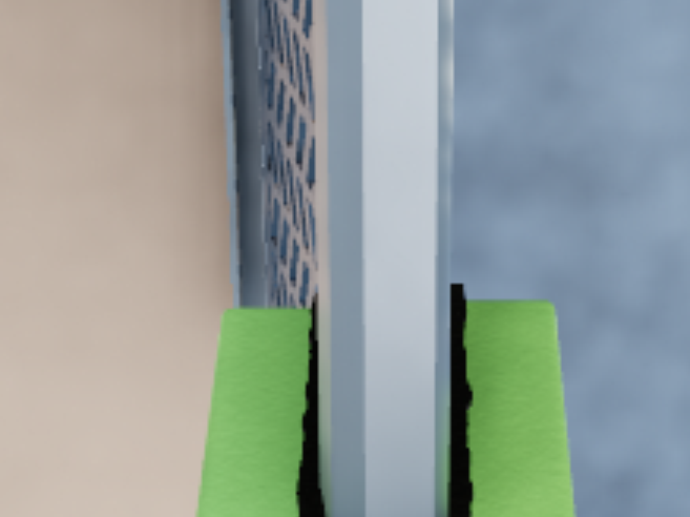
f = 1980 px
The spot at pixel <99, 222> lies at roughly 0.402 m from the camera.
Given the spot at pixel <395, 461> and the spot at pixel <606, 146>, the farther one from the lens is the spot at pixel <606, 146>.
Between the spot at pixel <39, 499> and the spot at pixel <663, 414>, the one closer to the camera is the spot at pixel <663, 414>.
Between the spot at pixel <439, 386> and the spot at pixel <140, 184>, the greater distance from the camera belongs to the spot at pixel <140, 184>.
